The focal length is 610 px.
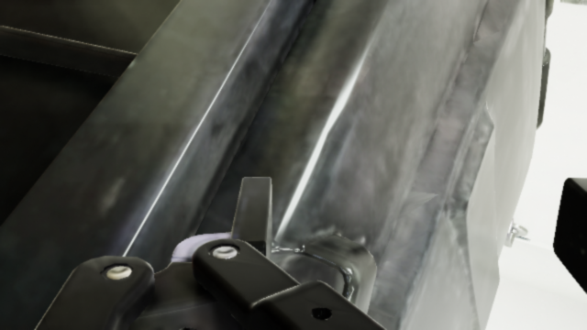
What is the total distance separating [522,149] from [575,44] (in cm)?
67.5

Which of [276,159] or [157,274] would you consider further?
[276,159]

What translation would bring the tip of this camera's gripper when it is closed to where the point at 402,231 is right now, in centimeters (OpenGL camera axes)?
(1.5, -1.9, -9.3)

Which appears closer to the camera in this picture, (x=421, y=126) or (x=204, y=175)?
(x=204, y=175)

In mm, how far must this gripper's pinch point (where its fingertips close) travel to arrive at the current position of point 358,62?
67

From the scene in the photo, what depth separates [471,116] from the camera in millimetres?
288

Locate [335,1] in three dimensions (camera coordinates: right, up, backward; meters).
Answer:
(0.015, 0.061, -0.228)

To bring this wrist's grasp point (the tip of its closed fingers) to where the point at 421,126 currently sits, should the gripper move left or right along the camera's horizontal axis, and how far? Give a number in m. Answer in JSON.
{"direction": "right", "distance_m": 0.024}

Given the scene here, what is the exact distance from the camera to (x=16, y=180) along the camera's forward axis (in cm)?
26.7

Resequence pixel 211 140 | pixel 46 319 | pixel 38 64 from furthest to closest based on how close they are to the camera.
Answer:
1. pixel 38 64
2. pixel 211 140
3. pixel 46 319

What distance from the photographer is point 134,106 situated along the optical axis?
199 mm

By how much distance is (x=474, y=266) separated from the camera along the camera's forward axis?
357mm

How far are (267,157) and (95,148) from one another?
55mm

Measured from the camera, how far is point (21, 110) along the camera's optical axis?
28.9 cm

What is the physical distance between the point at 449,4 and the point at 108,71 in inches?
5.96

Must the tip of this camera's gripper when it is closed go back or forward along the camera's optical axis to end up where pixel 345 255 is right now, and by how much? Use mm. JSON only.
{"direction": "forward", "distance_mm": 31}

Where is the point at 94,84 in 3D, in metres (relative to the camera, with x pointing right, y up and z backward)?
(-0.092, 0.037, -0.282)

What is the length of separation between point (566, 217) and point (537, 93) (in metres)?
0.312

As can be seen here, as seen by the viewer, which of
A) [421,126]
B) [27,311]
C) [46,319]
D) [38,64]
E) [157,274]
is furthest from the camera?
[38,64]

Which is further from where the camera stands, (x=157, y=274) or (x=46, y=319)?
(x=157, y=274)

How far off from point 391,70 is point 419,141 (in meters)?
0.048

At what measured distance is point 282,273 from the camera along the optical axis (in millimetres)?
105

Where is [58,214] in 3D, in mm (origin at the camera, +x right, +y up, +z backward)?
(-71, -15, -186)

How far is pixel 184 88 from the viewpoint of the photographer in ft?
0.648

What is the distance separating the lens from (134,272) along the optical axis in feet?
0.348

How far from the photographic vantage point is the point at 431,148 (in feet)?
0.902
